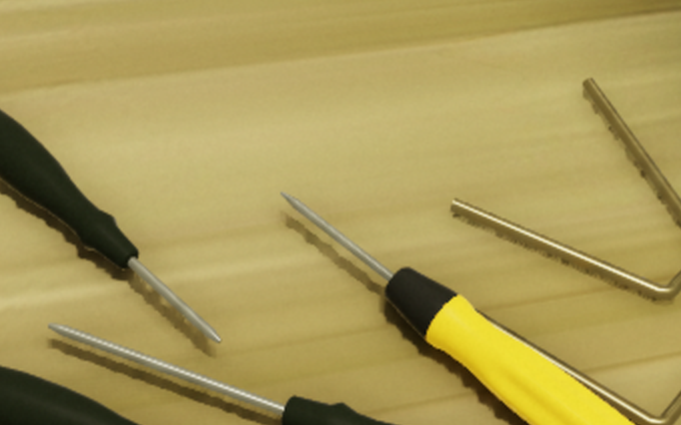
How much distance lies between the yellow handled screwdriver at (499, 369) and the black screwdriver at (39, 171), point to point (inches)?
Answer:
Looks like 5.7 inches.
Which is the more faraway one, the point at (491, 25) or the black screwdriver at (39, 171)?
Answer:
The point at (491, 25).
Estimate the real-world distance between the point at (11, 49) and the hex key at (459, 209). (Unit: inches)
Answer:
Somewhere around 6.1 inches.
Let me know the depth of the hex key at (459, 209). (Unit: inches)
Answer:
Roughly 18.1 inches from the viewpoint.
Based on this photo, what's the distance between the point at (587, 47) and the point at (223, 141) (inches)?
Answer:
Just about 5.5 inches.
